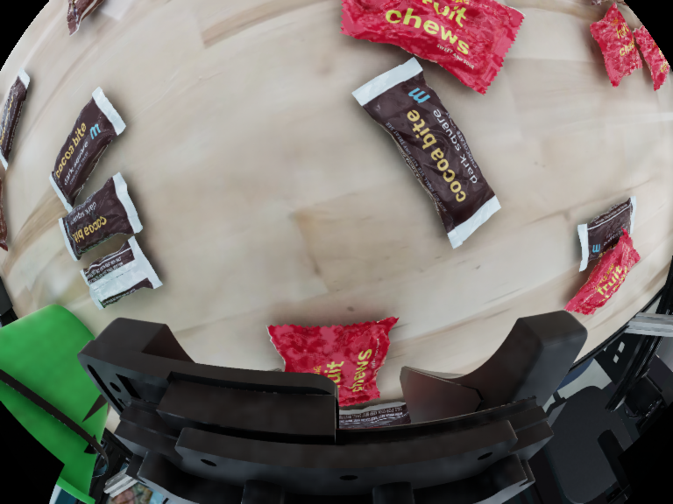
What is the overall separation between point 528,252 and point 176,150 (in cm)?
19.8

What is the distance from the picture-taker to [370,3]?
7.0cm

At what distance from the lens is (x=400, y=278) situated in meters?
0.131

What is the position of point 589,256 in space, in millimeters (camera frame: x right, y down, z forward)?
(171, 3, 120)

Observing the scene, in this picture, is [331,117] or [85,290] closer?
[331,117]

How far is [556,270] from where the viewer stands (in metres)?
0.133

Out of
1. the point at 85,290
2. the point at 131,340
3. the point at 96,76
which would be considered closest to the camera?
the point at 131,340

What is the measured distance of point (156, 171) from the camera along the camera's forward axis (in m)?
0.107

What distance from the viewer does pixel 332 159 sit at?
4.28 inches

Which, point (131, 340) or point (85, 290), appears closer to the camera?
point (131, 340)

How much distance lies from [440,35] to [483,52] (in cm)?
2.3

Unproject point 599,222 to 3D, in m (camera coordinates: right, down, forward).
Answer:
(0.172, -0.019, 0.110)

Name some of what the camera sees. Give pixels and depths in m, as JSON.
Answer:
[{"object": "candy bar", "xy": [105, 273], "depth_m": 0.114}, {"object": "red candy bag", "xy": [606, 274], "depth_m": 0.115}]

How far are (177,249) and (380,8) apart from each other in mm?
148

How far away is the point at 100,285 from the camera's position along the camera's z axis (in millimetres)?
118

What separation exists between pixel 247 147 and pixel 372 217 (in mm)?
65

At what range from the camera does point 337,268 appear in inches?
5.05

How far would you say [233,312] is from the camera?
13.8cm
